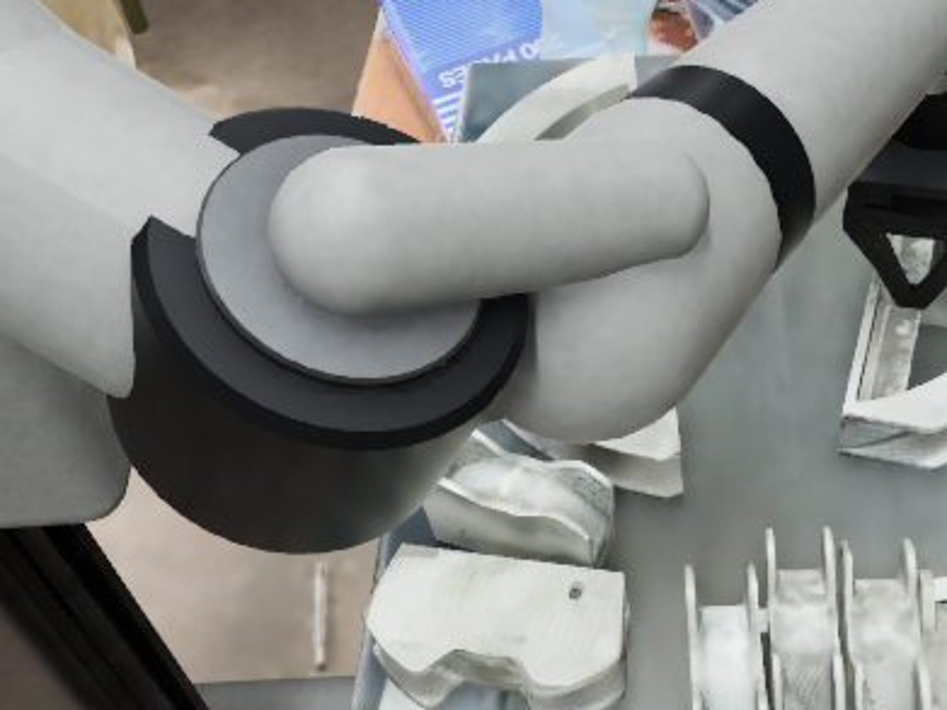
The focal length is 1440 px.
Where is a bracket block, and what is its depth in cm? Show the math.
Pixel: (546, 650)
Edges: (363, 622), (626, 657)
Size in the image = sqrt((626 - 363)**2 + (657 - 622)**2) = 265 px
Physical size ~ 11.8 cm
Depth = focal length * physical size / size in the image = 1440 * 11.8 / 265 = 64.1 cm
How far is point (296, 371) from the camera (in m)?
0.293
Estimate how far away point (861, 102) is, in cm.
40.4
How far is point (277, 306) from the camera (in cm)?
29.6
